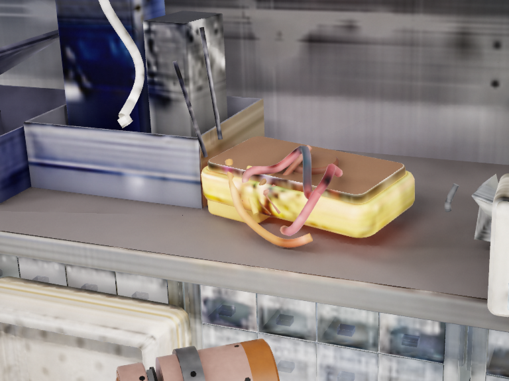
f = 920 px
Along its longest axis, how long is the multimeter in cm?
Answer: 17.9 centimetres
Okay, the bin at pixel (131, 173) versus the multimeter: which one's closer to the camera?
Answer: the multimeter
